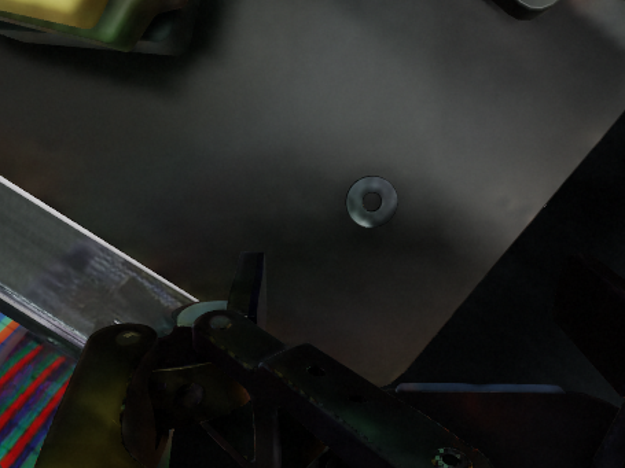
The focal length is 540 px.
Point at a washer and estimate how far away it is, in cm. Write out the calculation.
Position in the image: (388, 212)
Edge pixels: (345, 201), (398, 201)
Span in the image = 398 - 345 = 53 px
Physical span ≈ 1.9 cm
Distance from the camera = focal length · physical span / span in the image = 540 · 1.9 / 53 = 19.4 cm
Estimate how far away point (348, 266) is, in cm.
20.6
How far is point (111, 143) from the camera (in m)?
0.196
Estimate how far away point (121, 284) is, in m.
1.092
